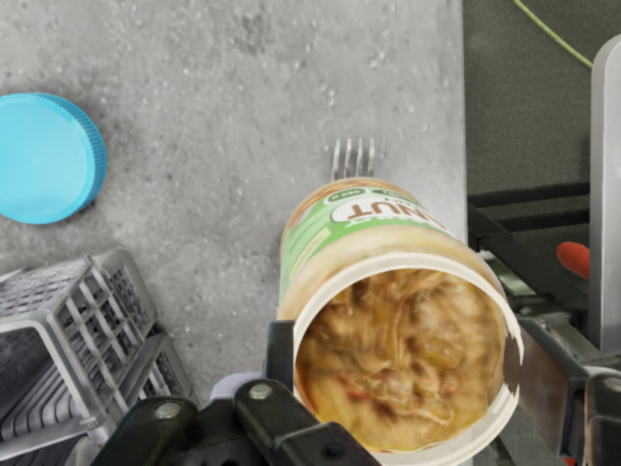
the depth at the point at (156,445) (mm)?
Around 100 millimeters
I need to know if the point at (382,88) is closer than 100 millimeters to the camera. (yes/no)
No
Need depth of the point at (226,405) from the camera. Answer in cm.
Around 12.2 centimeters
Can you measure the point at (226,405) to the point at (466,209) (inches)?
Around 9.8 inches
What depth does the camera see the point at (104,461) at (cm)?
Around 9.5 centimeters
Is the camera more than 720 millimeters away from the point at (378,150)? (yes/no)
No
